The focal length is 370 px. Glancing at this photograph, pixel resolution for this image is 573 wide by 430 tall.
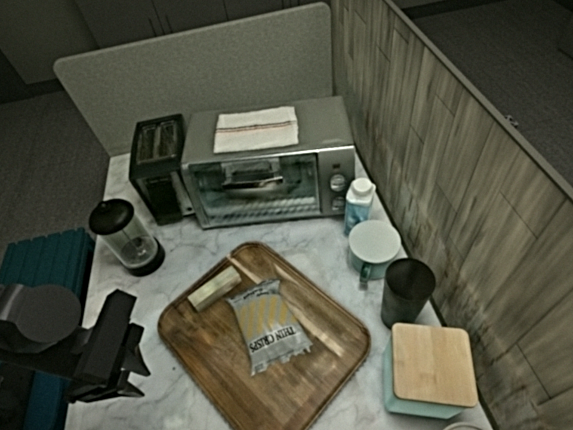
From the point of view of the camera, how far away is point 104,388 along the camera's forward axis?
43.9cm

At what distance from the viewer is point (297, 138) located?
844 mm

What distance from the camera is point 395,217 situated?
0.927 metres

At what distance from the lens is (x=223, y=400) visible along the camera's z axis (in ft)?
2.346

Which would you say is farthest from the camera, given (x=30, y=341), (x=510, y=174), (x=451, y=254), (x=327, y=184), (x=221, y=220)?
(x=221, y=220)

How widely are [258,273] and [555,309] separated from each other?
0.588 meters

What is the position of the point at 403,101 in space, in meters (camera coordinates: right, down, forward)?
(0.229, -0.221, 0.718)

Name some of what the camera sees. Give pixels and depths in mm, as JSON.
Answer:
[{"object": "brown wooden tray", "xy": [252, 402], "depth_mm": 706}, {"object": "teal box", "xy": [426, 353], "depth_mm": 599}, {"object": "silver toaster oven", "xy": [222, 196], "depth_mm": 889}, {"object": "french press", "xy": [119, 218], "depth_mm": 791}, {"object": "white striped towel", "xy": [275, 124], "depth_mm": 878}, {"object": "teal mug", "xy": [376, 242], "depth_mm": 807}]

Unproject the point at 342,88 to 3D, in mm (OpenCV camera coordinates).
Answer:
(172, -390, 1135)

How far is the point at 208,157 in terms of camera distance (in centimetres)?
84.3

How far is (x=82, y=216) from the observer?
80.43 inches

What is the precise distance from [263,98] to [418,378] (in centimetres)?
92.3

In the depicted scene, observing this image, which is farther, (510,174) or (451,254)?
(451,254)

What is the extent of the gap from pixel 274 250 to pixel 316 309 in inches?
7.60

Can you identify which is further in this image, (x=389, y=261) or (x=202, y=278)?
(x=202, y=278)

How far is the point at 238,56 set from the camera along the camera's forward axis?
3.506ft

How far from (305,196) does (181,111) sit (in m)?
0.535

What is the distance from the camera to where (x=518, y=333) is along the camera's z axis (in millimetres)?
520
